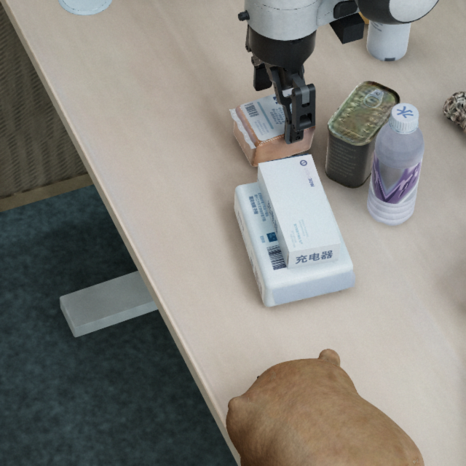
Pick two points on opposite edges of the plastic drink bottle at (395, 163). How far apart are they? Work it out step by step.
Actual size ≈ 5.3 cm
Endpoints: (373, 160), (420, 168)
Apparent size = √((420 − 373)² + (168 − 160)²) = 48 px
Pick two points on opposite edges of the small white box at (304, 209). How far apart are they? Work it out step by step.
Actual size ≈ 6.7 cm
Endpoints: (270, 221), (327, 202)
Apparent size = √((327 − 270)² + (221 − 202)²) = 60 px
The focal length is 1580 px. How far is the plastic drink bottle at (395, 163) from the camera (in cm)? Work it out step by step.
Depth = focal length × actual size ÷ apparent size = 1580 × 5.3 ÷ 48 = 174.5 cm
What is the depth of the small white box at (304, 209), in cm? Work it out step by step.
Depth = focal length × actual size ÷ apparent size = 1580 × 6.7 ÷ 60 = 176.4 cm
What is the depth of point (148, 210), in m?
1.84
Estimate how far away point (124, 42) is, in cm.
201.1
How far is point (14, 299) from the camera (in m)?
2.67
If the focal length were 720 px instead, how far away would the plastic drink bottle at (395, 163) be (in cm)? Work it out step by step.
Depth = focal length × actual size ÷ apparent size = 720 × 5.3 ÷ 48 = 79.5 cm
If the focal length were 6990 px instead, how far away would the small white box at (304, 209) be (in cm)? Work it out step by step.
Depth = focal length × actual size ÷ apparent size = 6990 × 6.7 ÷ 60 = 780.5 cm
